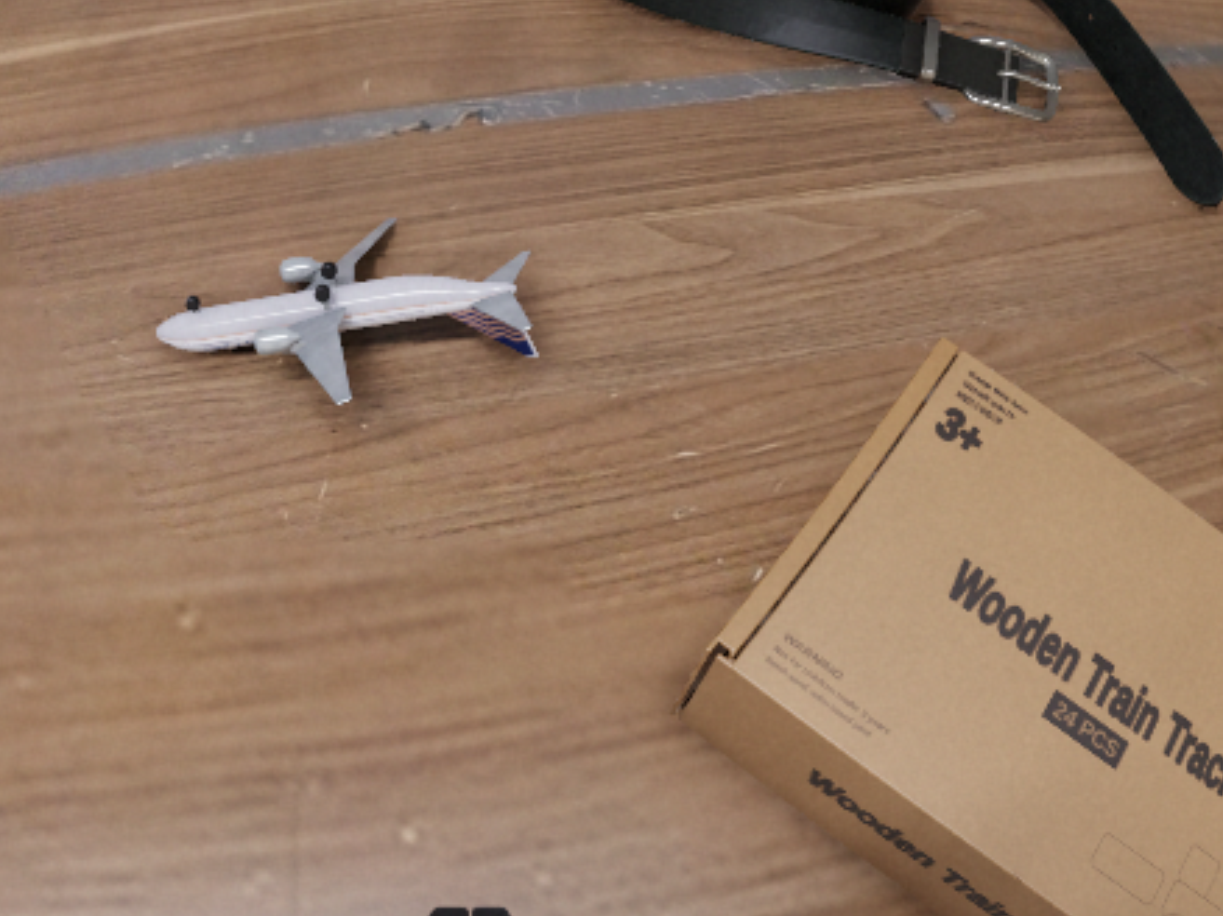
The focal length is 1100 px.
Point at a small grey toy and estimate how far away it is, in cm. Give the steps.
Location: (347, 305)
Edges: (199, 351), (516, 274)
Size in pixels = sqrt((516 - 199)^2 + (351 - 274)^2) = 326 px
Actual size ≈ 12.5 cm
Distance = focal length * actual size / size in pixels = 1100 * 12.5 / 326 = 42.2 cm
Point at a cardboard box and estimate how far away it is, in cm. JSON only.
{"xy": [1182, 855], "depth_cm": 23.8}
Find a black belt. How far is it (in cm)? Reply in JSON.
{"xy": [1190, 160], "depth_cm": 47.5}
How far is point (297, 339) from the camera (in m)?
0.384
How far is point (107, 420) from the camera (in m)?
0.400
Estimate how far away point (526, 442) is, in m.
0.396
